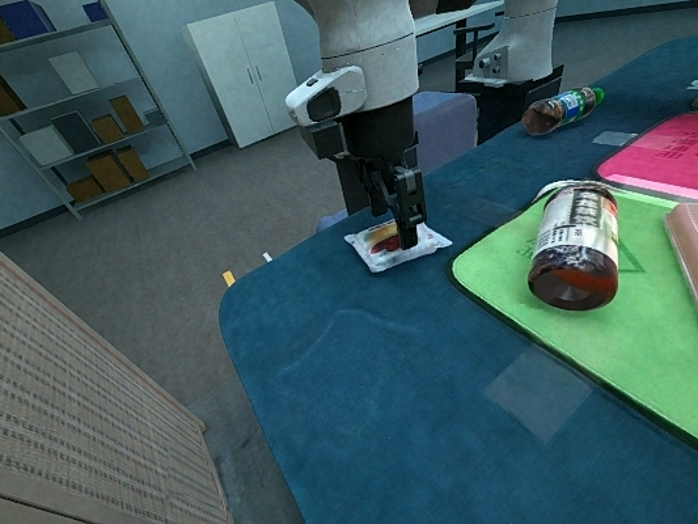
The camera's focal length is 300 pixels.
The cola bottle located at column 575, row 106 is how far from the camera?
57.6 centimetres
Q: distance between the cola bottle located at column 575, row 106 and the dark brown tea bottle located at column 583, row 241?
44.5 centimetres
Which one is more distant from the lens: the point at column 157, row 442 or the dark brown tea bottle located at column 583, row 241?
The point at column 157, row 442
I'm trying to figure out if the point at column 328, row 144 or the point at column 159, row 487 is closer to the camera. Which?
The point at column 328, row 144
Say how far the point at column 328, row 144 is from the point at column 540, row 125.
50.3 centimetres
Which is at less depth: the point at column 153, row 436 or the point at column 398, row 147?
The point at column 398, row 147
Tell me if the point at column 540, row 125 is nearer to the camera than 24 centimetres.
No
